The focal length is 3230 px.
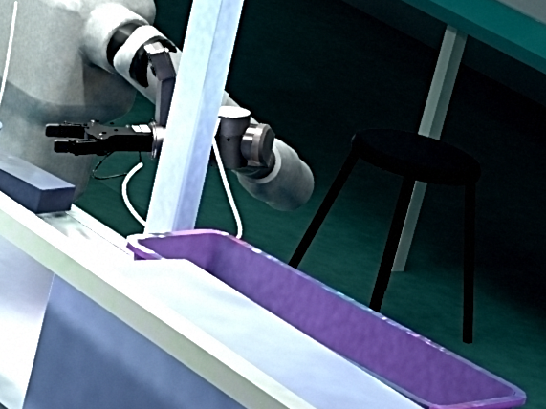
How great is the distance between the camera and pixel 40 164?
5195 mm

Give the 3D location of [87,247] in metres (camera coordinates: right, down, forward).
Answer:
(-0.234, 0.054, 4.084)

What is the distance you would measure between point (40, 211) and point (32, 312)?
0.369 m

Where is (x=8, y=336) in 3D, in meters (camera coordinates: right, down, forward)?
(-0.303, 0.152, 3.697)

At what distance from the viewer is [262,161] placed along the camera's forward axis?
4.805 m

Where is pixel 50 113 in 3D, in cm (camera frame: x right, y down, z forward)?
(-35.4, -14.5, 513.2)

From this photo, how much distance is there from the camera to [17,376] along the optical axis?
358.4 cm

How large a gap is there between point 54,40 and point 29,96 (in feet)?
0.348

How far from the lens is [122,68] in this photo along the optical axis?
5022 mm

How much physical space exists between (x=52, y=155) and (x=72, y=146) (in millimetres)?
501

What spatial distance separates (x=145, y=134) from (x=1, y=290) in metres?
0.945

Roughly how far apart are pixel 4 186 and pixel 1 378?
25.54 inches

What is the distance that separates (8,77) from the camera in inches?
203.83

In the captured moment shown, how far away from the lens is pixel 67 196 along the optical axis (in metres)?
4.175

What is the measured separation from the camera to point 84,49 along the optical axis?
5.097m

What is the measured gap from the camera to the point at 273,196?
502.6 cm

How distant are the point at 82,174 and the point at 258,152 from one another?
0.550m

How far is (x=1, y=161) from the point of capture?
4.207m
